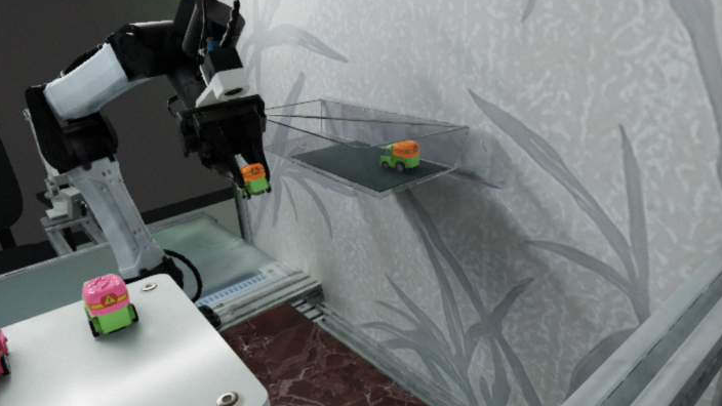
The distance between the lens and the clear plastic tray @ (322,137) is 0.600 meters.
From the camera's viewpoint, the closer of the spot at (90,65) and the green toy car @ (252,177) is the green toy car @ (252,177).
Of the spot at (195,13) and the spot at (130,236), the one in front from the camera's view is the spot at (195,13).
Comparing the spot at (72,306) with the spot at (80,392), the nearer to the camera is the spot at (80,392).
